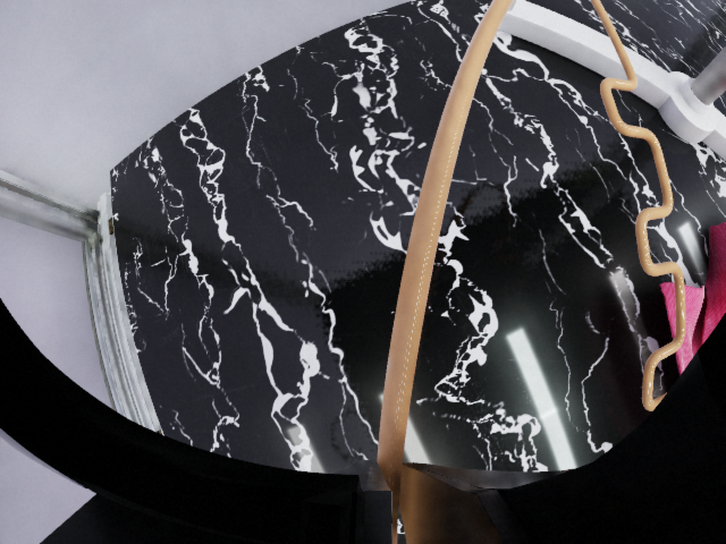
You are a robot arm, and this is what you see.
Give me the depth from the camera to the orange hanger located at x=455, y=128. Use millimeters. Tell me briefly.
Roughly 74 millimetres.
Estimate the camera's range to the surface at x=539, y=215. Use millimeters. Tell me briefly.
Approximately 190 millimetres.
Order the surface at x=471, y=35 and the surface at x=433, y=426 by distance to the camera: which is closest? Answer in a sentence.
It's the surface at x=433, y=426.
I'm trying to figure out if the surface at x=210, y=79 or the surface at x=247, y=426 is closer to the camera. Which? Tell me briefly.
Should be the surface at x=247, y=426.
